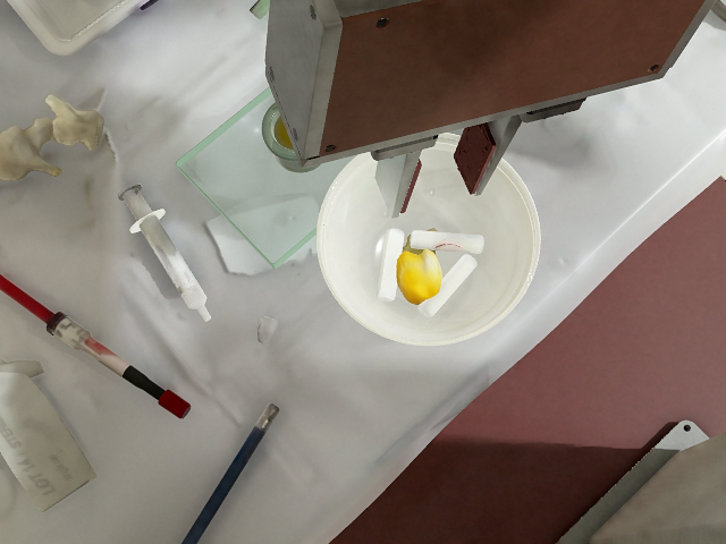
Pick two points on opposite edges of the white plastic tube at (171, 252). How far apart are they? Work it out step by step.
Physical size ≈ 7.7 cm
Opposite edges: (122, 188), (206, 298)
Size in the image = sqrt((206 - 122)^2 + (298 - 188)^2) = 138 px
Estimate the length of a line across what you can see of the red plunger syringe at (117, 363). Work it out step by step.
Physical size ≈ 7.2 cm
Opposite edges: (50, 318), (162, 393)
Size in the image = sqrt((162 - 50)^2 + (393 - 318)^2) = 135 px
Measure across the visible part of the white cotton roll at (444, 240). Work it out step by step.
Physical size ≈ 3.8 cm
Opposite edges: (410, 238), (483, 244)
Size in the image = sqrt((483 - 410)^2 + (244 - 238)^2) = 73 px
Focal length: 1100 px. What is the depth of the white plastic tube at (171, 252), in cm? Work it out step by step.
Depth = focal length * physical size / size in the image = 1100 * 7.7 / 138 = 61.4 cm
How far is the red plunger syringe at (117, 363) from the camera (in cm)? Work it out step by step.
Depth = focal length * physical size / size in the image = 1100 * 7.2 / 135 = 58.7 cm
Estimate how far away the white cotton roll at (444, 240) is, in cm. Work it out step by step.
Depth = focal length * physical size / size in the image = 1100 * 3.8 / 73 = 57.3 cm
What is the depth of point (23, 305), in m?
0.589
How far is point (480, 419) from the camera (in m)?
1.030
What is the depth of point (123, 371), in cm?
57.6
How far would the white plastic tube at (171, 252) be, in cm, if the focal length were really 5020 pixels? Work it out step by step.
Depth = focal length * physical size / size in the image = 5020 * 7.7 / 138 = 280.1 cm
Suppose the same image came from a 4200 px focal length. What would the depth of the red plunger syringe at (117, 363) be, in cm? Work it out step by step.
Depth = focal length * physical size / size in the image = 4200 * 7.2 / 135 = 224.0 cm
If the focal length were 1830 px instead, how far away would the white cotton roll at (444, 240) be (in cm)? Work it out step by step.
Depth = focal length * physical size / size in the image = 1830 * 3.8 / 73 = 95.3 cm
